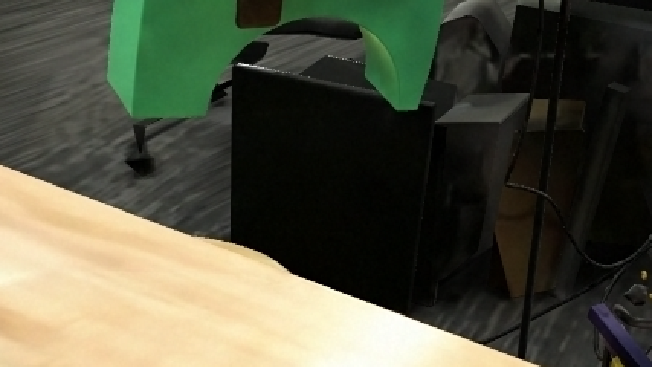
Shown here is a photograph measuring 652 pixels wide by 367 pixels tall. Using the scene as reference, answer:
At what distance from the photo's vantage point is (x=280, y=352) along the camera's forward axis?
0.83 metres

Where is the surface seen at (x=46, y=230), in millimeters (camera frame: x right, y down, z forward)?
(-203, 35, 972)

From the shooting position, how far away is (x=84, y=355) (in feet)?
2.67

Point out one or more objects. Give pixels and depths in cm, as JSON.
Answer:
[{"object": "large green arch", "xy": [148, 74], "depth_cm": 57.4}]

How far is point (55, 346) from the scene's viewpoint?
2.704ft

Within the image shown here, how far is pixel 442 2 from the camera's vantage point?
617 millimetres

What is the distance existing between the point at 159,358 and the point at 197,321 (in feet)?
0.17

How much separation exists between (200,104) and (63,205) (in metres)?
0.45

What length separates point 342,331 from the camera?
0.85 meters

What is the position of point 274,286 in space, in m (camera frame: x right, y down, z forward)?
(-0.036, 0.072, 0.906)

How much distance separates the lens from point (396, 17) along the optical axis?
611mm

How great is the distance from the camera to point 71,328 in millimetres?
845

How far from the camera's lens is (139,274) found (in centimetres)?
91.5
